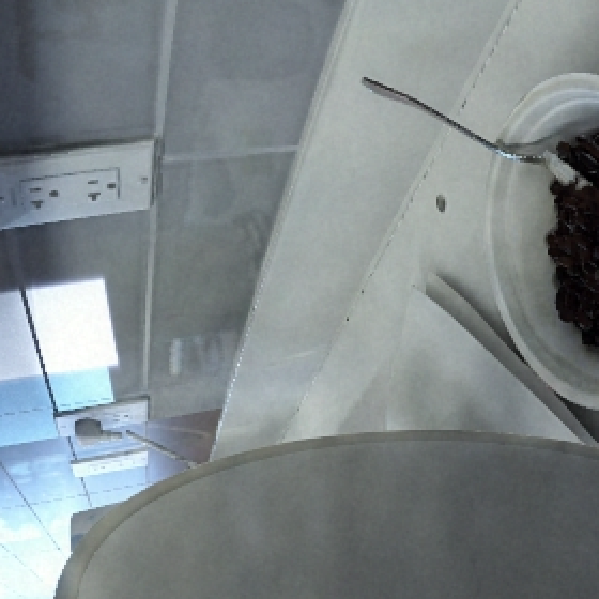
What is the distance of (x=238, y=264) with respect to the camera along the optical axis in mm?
613

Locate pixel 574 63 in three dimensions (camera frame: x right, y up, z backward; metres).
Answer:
(0.151, 0.132, -0.358)

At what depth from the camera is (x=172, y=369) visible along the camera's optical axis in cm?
76.7

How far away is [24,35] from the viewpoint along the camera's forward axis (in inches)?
13.46

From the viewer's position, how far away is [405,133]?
1.641 ft

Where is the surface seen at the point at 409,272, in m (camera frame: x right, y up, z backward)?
(0.092, 0.022, -0.591)

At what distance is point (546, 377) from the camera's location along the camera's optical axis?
13.41 inches

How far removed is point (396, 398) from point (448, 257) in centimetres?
14.2

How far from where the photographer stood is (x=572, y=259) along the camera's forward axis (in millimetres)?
347

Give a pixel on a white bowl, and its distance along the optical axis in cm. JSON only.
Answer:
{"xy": [523, 242], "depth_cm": 37.0}

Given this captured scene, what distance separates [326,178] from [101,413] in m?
0.442

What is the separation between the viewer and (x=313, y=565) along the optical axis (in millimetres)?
122

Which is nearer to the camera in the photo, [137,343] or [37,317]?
[37,317]

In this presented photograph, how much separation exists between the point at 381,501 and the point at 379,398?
1.887 ft

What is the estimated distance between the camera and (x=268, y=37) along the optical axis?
1.296ft

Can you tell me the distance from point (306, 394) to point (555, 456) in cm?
81.0
